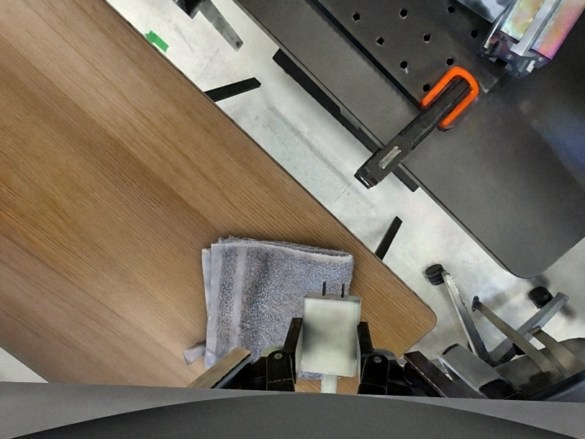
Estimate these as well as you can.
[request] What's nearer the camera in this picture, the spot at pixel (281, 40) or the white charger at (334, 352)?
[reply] The white charger at (334, 352).
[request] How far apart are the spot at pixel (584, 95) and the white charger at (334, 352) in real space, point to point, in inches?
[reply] 11 inches.
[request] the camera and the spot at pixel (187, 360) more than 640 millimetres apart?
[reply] No.
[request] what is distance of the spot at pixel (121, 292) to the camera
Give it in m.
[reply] 0.41 metres.
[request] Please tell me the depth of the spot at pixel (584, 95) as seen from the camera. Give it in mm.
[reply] 210 millimetres.
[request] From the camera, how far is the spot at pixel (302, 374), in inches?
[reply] 14 inches.
